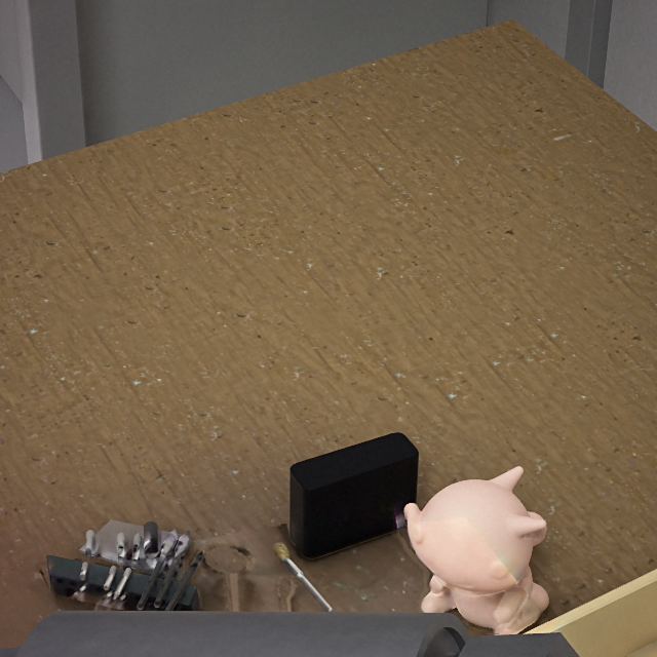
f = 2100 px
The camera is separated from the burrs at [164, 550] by thirty-five inches.
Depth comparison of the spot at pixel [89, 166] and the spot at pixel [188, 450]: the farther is the spot at pixel [89, 166].
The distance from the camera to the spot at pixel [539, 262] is forty-three inches.
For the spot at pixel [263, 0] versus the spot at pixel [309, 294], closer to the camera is the spot at pixel [309, 294].
